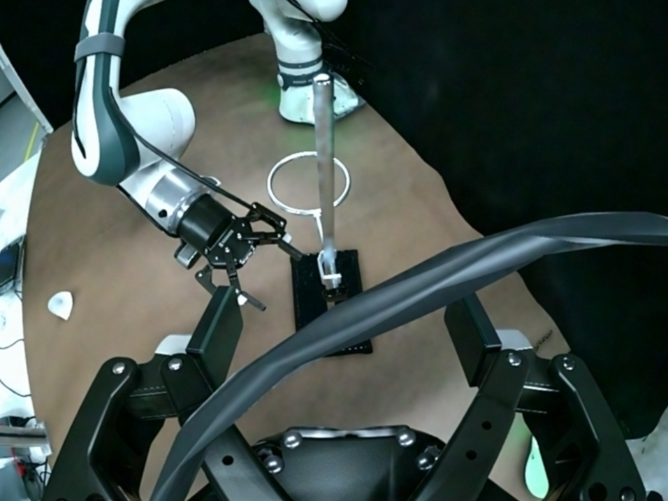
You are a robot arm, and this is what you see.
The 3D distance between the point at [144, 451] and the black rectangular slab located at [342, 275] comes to 51.5 cm.
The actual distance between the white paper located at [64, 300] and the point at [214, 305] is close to 78.7 cm.
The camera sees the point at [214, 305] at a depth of 10.5 cm.
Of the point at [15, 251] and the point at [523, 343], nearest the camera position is the point at [523, 343].
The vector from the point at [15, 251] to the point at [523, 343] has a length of 116.6 cm.
